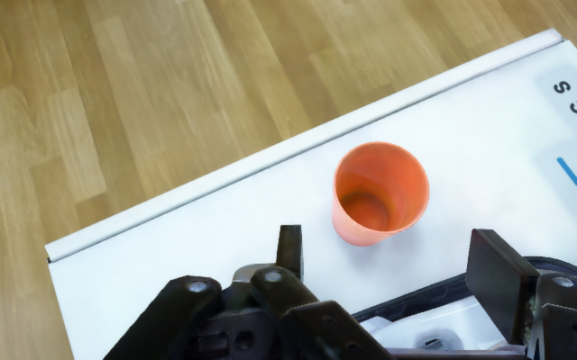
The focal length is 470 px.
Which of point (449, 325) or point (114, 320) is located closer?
point (449, 325)

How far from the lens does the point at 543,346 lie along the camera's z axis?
90 mm

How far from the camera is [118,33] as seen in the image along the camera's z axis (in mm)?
436

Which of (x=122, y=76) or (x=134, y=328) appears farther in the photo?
(x=122, y=76)

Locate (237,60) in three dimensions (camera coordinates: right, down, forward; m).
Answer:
(-0.045, -0.107, 0.424)

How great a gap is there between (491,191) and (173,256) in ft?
0.564

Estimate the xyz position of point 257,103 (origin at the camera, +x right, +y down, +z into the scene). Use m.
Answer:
(-0.027, -0.065, 0.406)

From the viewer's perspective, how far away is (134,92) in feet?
1.350

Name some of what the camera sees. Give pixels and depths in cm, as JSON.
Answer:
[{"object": "orange cup", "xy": [376, 206], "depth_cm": 24.9}]

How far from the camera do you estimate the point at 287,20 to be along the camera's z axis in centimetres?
44.1

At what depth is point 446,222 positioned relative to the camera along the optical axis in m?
0.249

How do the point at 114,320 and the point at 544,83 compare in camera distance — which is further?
the point at 544,83

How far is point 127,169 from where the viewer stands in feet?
1.259

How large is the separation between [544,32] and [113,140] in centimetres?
32.5

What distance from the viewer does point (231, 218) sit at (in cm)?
25.0

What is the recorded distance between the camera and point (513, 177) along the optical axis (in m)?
0.259

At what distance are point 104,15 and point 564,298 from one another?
446mm

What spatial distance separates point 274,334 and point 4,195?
0.339 m
